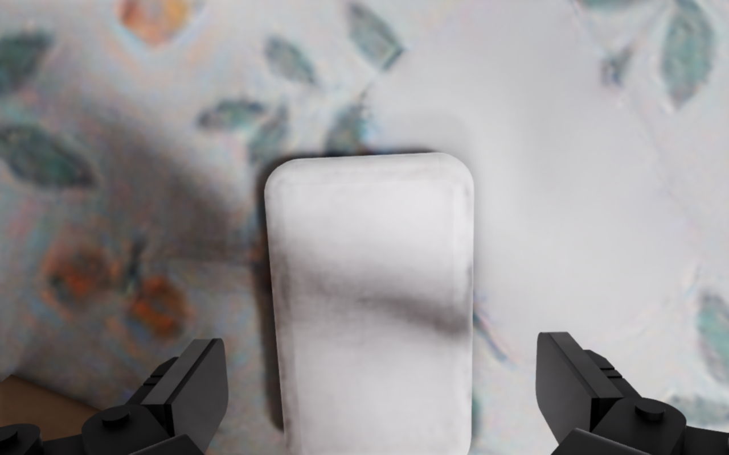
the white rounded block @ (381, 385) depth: 17.7cm
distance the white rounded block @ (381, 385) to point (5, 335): 14.1cm
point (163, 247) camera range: 19.0cm
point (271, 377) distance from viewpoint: 20.0cm
